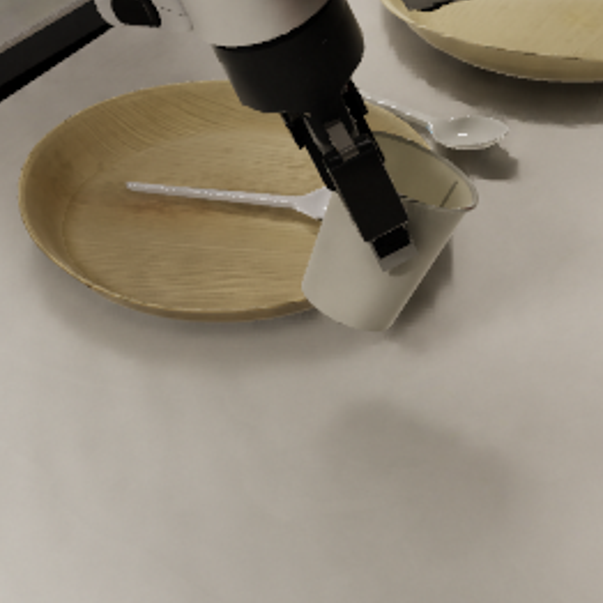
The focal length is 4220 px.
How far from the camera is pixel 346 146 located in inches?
87.01

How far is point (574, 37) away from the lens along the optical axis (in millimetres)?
2661

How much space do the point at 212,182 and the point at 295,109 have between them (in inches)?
12.89

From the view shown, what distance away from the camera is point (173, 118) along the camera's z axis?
2583 mm

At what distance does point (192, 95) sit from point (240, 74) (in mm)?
377

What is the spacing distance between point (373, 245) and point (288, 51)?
0.13 meters

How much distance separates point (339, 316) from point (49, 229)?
247 millimetres

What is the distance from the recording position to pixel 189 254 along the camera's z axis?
2475mm

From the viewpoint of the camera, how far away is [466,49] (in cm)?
261.8

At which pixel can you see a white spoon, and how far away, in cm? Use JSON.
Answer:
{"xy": [321, 201], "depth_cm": 251.1}

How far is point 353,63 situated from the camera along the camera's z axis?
221.9 cm

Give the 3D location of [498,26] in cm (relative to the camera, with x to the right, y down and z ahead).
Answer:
(12.5, -17.4, 267.6)

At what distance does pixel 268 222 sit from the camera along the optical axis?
250.1 cm

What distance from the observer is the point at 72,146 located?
2545 mm

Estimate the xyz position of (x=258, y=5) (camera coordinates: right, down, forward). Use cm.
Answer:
(-2.2, -15.1, 216.3)
